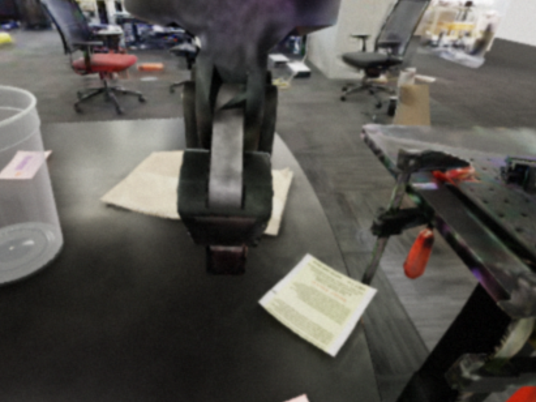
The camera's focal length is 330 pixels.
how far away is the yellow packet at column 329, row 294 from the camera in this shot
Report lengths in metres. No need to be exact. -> 0.23 metres
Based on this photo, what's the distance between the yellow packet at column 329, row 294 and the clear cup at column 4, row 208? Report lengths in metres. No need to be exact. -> 0.21 metres
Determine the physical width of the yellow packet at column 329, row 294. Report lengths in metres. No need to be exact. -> 0.06 metres
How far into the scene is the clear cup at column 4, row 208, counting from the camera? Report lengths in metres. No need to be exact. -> 0.20 metres
